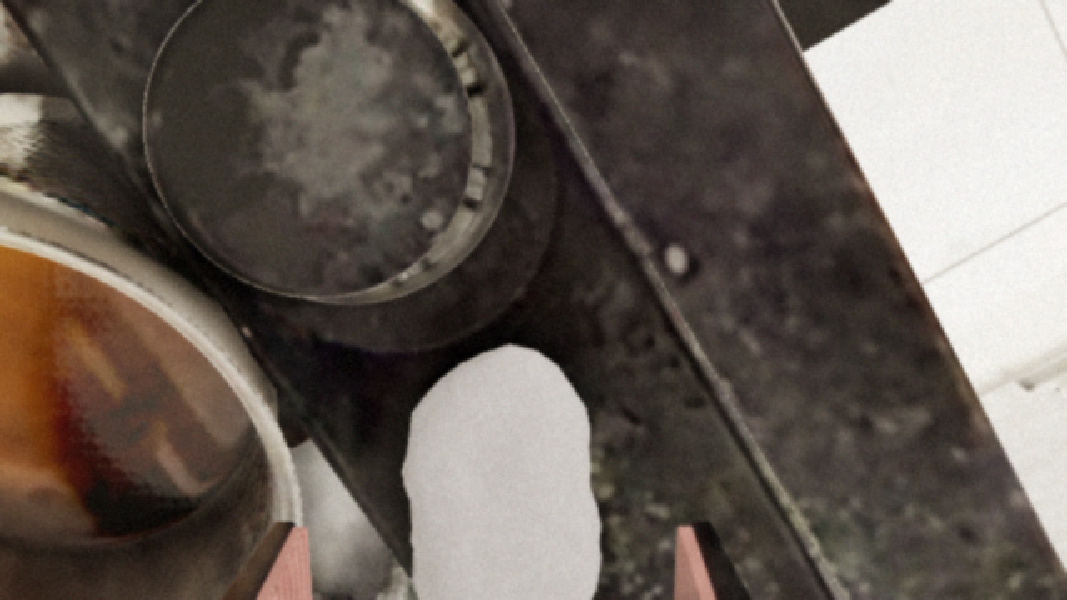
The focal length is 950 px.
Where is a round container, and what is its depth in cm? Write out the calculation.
Position in the image: (307, 169)
Edge pixels: (145, 149), (473, 149)
Size in the image = 473 − 145 = 328 px
Real size ≈ 6.9 cm
Depth = focal length × real size ÷ size in the image = 950 × 6.9 ÷ 328 = 20.0 cm
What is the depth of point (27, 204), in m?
0.20
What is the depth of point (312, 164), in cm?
20.1
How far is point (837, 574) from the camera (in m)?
0.22
